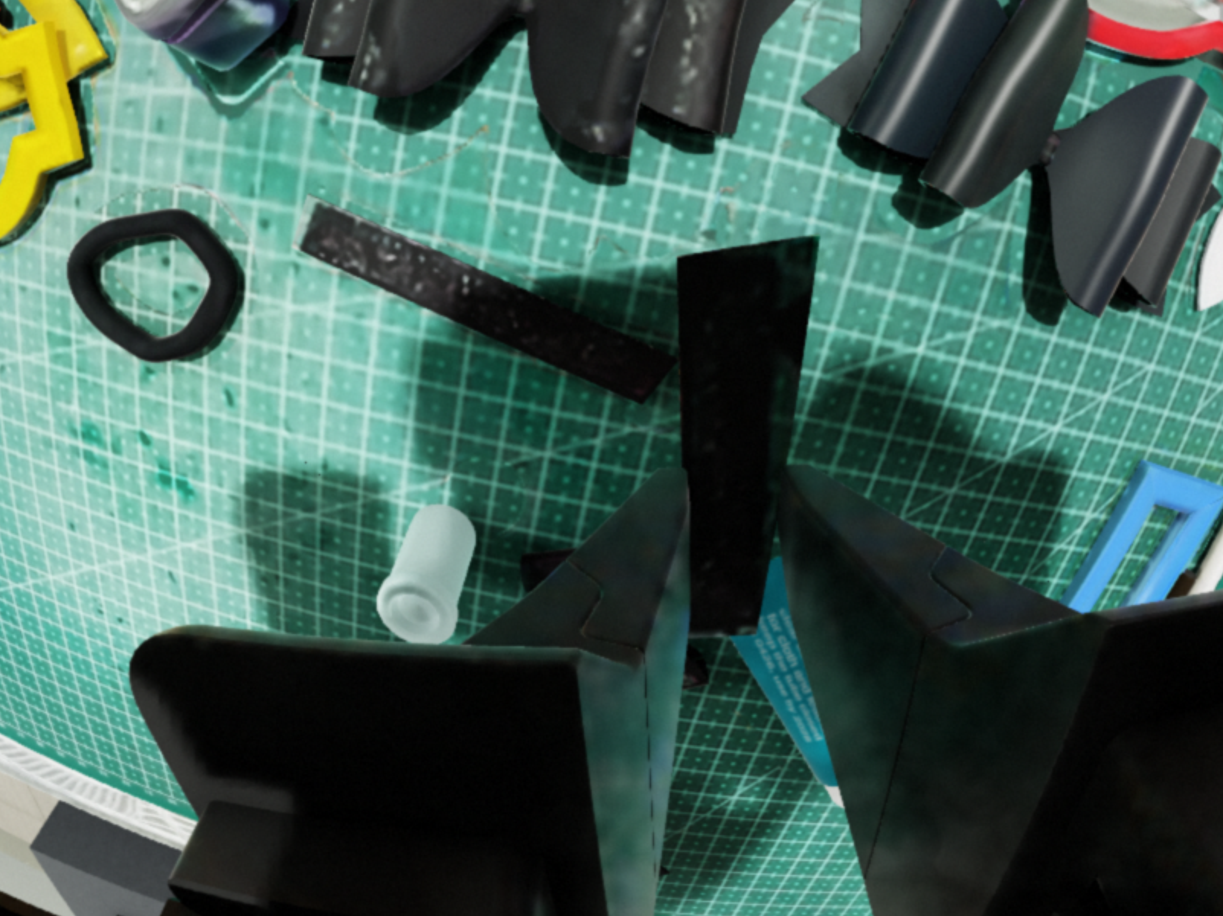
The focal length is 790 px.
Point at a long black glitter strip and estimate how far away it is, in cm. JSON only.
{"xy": [403, 267], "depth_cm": 14.8}
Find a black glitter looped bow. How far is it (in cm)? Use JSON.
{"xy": [622, 46], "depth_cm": 11.9}
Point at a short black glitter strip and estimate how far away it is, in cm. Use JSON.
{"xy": [740, 404], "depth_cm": 10.5}
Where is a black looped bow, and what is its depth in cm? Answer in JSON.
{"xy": [947, 54], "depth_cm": 12.6}
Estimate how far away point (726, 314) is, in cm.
10.1
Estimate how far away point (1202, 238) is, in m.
0.15
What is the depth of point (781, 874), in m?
0.22
